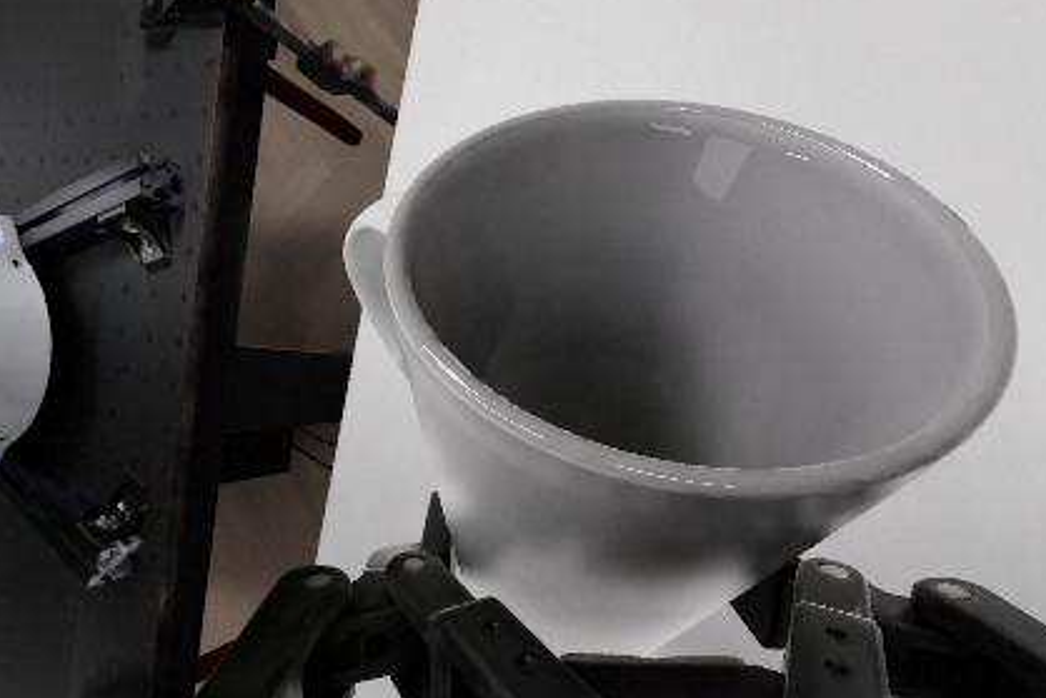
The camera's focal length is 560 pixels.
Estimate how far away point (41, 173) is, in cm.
44.0
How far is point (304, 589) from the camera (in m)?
0.105
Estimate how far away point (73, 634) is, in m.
0.425
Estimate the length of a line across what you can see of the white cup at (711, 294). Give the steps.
Real size ≈ 8.9 cm
Opposite edges: (433, 477), (900, 172)
Size in pixels = sqrt((900 - 433)^2 + (477 - 172)^2) = 558 px
